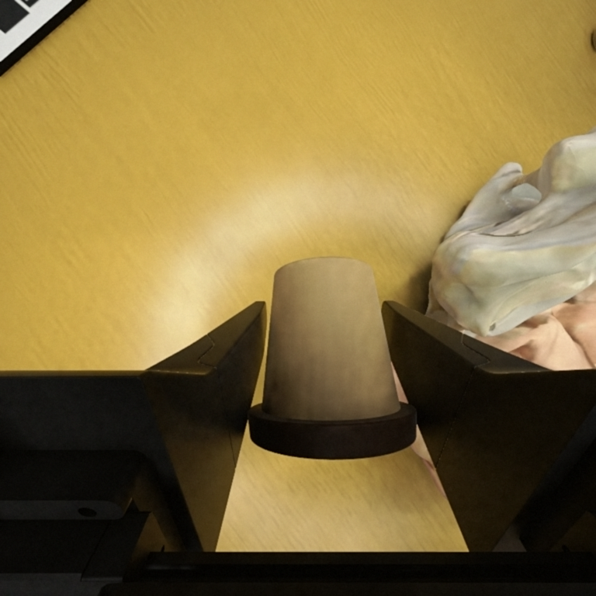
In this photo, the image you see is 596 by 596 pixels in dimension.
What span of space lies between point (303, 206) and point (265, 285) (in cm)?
6.7

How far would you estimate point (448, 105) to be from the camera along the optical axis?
22.5 cm

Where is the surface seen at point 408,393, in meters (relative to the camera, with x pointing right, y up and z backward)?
(0.036, -0.031, -0.088)

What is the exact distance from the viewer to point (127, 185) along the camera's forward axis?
0.183 metres

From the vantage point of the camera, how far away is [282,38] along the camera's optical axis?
0.206m

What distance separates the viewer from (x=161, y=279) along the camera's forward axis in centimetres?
18.3

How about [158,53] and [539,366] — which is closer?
[539,366]

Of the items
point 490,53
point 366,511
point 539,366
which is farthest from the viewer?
point 490,53

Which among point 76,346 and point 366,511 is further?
point 366,511

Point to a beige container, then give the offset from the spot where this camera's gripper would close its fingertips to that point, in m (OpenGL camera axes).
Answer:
(342,306), offset (0.003, 0.004, 0.033)

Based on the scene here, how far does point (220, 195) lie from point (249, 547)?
0.802 ft

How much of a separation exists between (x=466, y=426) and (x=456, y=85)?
28.4cm

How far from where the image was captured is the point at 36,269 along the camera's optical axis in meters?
0.172

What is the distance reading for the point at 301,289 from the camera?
0.081m

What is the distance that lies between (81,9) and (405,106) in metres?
0.244

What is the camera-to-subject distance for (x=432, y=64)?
22.5 centimetres

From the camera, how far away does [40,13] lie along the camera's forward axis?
176mm

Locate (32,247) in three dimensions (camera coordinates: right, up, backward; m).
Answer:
(-0.171, 0.032, -0.173)
